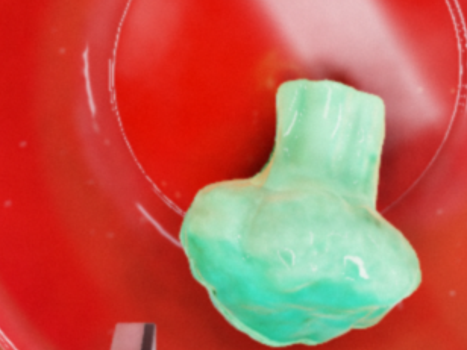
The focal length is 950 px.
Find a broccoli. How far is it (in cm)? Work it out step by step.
Position in the image: (331, 276)
Opposite edges: (185, 238), (375, 196)
Span in pixels = sqrt((375 - 185)^2 + (238 - 196)^2) = 195 px
Physical span: about 4.5 cm
Depth = focal length * physical span / span in pixels = 950 * 4.5 / 195 = 21.9 cm
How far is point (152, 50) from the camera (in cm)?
23.7
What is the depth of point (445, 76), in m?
0.240
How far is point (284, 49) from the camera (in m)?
0.238
